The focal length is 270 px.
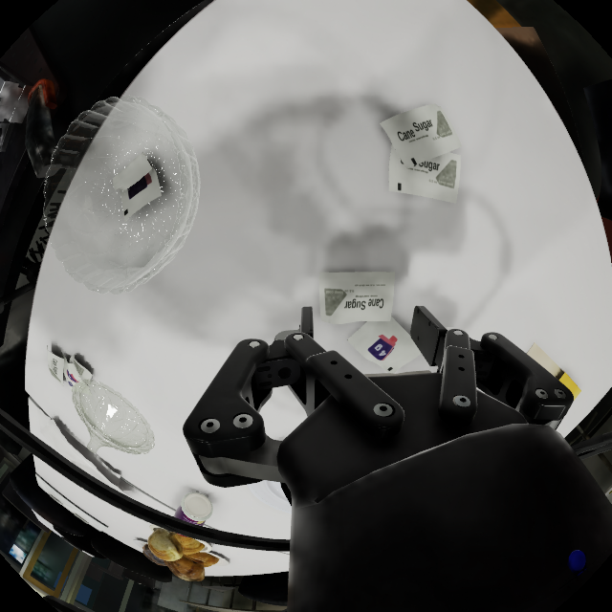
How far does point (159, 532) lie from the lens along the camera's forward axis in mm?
388

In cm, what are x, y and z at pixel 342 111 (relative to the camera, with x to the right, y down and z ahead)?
(2.5, -13.1, 14.9)

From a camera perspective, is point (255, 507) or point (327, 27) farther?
point (255, 507)

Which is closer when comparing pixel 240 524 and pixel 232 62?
pixel 232 62

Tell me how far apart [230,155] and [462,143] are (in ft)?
0.55

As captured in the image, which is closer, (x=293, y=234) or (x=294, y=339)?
(x=294, y=339)

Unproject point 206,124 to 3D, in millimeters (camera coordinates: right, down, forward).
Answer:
(-70, -127, 152)

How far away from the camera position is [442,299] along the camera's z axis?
19.8 centimetres

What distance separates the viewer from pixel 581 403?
0.842ft

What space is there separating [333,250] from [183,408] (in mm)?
215

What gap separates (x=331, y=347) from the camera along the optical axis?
21.5cm

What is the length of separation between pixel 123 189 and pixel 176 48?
0.403ft

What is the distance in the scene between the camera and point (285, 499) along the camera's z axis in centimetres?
30.0

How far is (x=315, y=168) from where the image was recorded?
6.49 inches

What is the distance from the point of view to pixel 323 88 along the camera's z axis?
0.467ft

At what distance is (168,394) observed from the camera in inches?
9.45

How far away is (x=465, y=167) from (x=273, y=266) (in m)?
0.16

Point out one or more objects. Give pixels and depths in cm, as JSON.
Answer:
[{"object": "clear bowl", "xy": [110, 262], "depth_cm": 16.3}, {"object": "cane sugar packet", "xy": [366, 289], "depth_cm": 19.0}, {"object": "white packet", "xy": [383, 340], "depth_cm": 20.1}, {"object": "clear glassware", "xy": [124, 433], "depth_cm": 24.0}]
